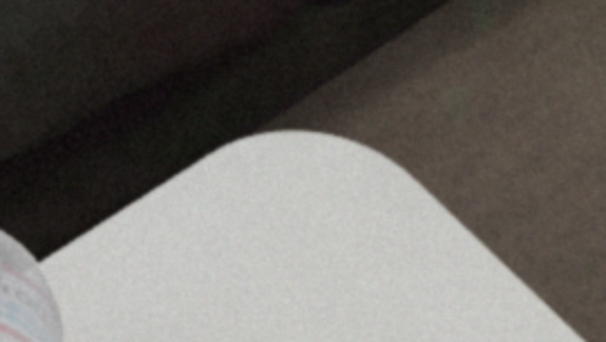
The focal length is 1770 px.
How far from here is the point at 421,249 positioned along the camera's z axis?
941 mm

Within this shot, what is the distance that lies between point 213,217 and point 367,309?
9.5 cm

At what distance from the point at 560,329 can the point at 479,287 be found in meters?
0.046

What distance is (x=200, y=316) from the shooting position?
90.0cm

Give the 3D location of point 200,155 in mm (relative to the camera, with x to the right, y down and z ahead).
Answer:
(-106, -16, 1828)

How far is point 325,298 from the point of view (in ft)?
3.006

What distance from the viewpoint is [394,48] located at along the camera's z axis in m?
1.993

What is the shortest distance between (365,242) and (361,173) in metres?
0.045

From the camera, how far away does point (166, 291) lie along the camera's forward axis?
2.972ft

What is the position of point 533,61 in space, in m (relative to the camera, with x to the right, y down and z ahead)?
(0.259, -0.124, 2.007)

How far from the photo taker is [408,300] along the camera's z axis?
0.922 m

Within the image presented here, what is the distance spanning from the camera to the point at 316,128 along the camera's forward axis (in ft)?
6.279

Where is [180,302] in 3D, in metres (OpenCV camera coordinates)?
(-0.063, 0.067, 0.903)

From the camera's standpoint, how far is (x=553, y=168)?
6.311 ft

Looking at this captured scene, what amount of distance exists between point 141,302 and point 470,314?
0.169m

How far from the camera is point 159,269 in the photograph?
91.3cm
